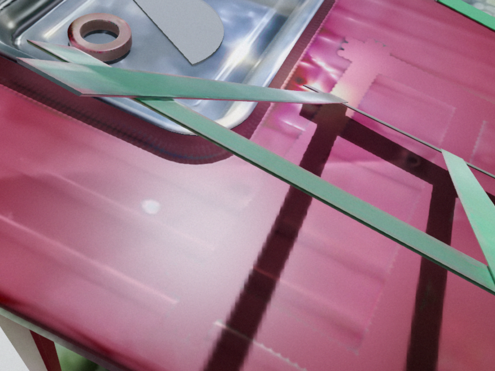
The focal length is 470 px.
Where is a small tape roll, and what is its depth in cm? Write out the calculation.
Location: (114, 52)
Edge pixels: (73, 21), (129, 48)
Apparent size = sqrt((129 - 73)^2 + (48 - 21)^2) = 62 px
Real size: about 4.6 cm
Distance from the camera = focal length * real size / apparent size = 470 * 4.6 / 62 = 34.9 cm
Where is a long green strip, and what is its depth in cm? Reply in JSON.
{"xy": [455, 4], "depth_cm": 44.0}
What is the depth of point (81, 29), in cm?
34.3
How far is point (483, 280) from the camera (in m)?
0.09
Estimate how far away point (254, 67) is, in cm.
35.6
